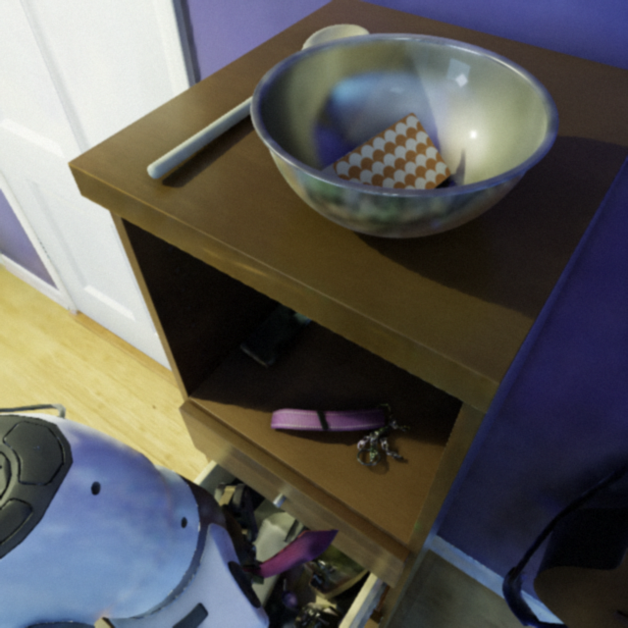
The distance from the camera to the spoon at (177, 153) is 42 cm.
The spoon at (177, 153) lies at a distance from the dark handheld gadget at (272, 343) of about 39 cm.
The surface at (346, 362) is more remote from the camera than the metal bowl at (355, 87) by 34 cm.
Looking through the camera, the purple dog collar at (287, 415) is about 68 cm away.
